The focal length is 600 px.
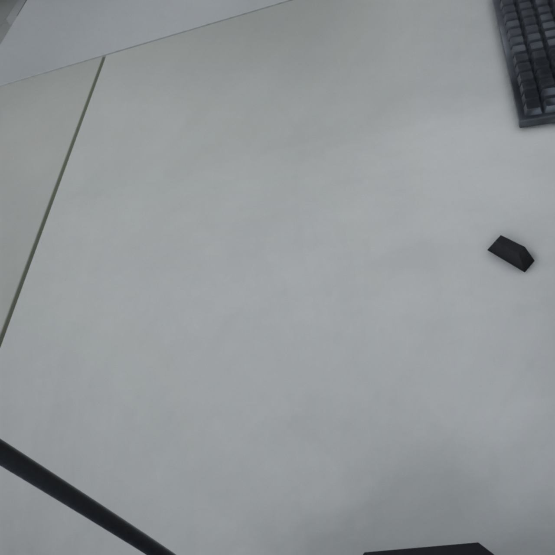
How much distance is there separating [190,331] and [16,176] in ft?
1.539

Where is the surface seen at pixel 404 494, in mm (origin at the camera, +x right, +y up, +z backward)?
(93, -159, -437)

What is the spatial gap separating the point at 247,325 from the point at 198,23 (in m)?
0.688

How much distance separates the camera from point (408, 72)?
77.3 centimetres

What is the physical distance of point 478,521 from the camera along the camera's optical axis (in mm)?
412

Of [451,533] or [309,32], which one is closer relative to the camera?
[451,533]

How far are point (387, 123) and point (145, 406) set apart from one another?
0.429 meters

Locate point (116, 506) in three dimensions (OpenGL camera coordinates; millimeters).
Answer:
(-134, -191, -498)

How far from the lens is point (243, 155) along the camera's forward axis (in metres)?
0.761

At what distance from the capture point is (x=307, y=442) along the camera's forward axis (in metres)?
0.485

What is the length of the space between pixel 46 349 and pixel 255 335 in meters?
0.237

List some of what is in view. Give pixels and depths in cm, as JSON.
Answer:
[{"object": "small rectangular block", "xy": [521, 256], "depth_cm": 52.5}]

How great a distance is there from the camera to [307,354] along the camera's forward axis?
1.771ft

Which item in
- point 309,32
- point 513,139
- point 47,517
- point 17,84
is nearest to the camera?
point 47,517

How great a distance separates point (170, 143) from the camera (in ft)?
2.716

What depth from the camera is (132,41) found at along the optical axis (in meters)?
1.081

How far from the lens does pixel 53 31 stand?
48.08 inches
